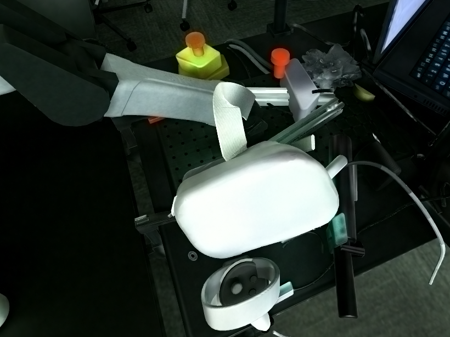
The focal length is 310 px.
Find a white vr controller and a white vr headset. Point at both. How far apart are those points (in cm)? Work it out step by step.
White vr controller: at (247, 296), depth ~ 36.2 cm
White vr headset: at (262, 209), depth ~ 30.5 cm
Difference across the image ~ 11.3 cm
Depth difference = 36.2 - 30.5 = 5.7 cm
Straight-line distance = sqrt(difference across the image**2 + depth difference**2) = sqrt(11.3**2 + 5.7**2) = 12.7 cm
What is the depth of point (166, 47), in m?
1.97
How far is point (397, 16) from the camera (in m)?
0.55
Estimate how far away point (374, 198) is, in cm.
55.2
